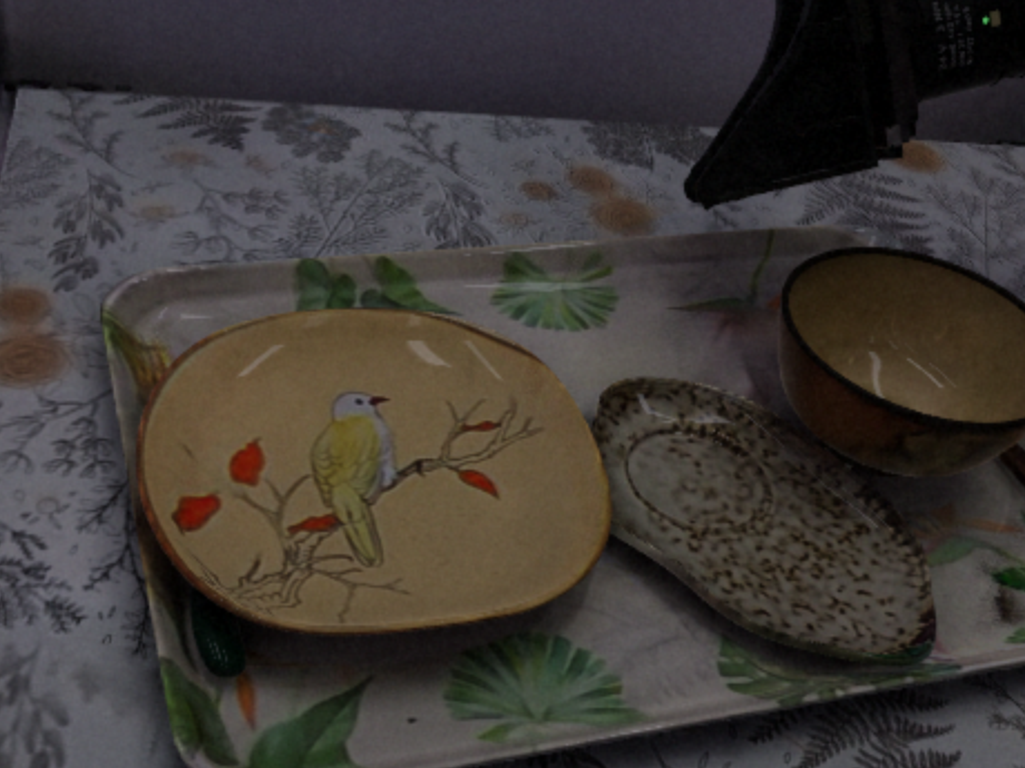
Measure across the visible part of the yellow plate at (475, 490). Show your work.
Actual span ≈ 19.6 cm
Opposite edges: (138, 485), (601, 455)
Span in the image = √((601 − 138)² + (485 − 455)²) = 464 px
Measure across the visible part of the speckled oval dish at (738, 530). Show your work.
Actual span ≈ 18.3 cm
Opposite edges: (597, 402), (933, 647)
Span in the image = √((933 − 597)² + (647 − 402)²) = 416 px
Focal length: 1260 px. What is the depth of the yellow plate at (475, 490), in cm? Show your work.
Depth = focal length × actual span / span in the image = 1260 × 19.6 / 464 = 53.2 cm
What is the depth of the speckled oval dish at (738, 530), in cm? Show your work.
Depth = focal length × actual span / span in the image = 1260 × 18.3 / 416 = 55.4 cm
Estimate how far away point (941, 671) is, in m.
0.505
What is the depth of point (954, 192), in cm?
81.7
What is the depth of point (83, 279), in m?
0.644
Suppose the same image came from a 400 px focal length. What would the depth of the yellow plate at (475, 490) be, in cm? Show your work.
Depth = focal length × actual span / span in the image = 400 × 19.6 / 464 = 16.9 cm
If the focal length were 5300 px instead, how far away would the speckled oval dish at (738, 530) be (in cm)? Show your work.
Depth = focal length × actual span / span in the image = 5300 × 18.3 / 416 = 233.1 cm
